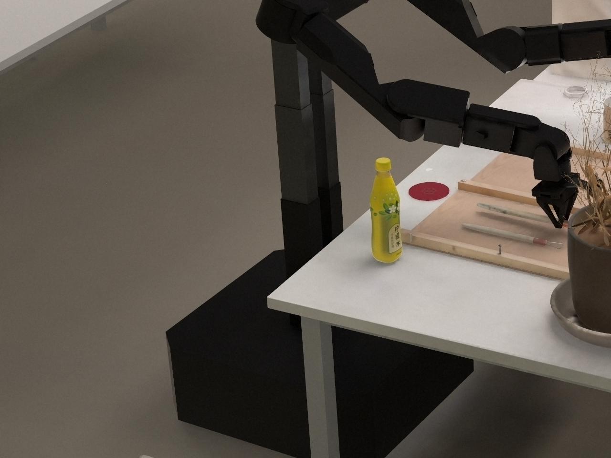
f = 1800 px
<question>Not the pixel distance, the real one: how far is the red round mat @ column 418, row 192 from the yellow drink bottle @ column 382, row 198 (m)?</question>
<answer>0.37</answer>
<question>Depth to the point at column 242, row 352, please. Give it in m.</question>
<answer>4.38</answer>
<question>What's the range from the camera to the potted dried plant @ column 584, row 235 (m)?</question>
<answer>3.38</answer>
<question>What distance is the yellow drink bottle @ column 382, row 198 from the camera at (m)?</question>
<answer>3.65</answer>
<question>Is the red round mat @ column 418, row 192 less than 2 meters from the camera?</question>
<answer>No</answer>
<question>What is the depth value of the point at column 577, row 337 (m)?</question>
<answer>3.39</answer>
